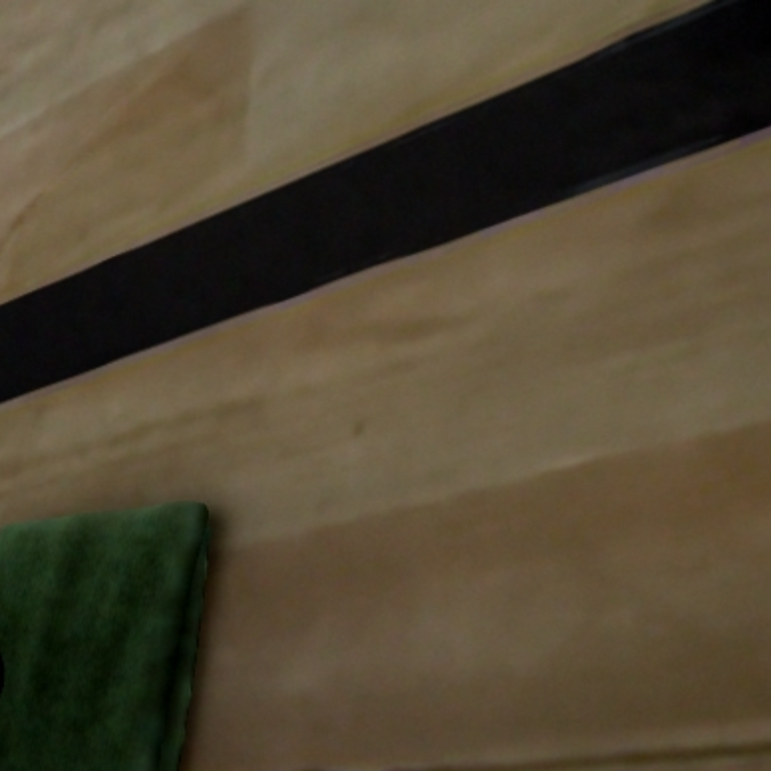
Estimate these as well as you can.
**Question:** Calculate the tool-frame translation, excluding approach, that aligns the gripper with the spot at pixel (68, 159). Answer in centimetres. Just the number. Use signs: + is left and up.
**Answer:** +15.5, -1.6

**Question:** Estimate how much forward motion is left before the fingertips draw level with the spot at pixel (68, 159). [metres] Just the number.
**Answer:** 0.298

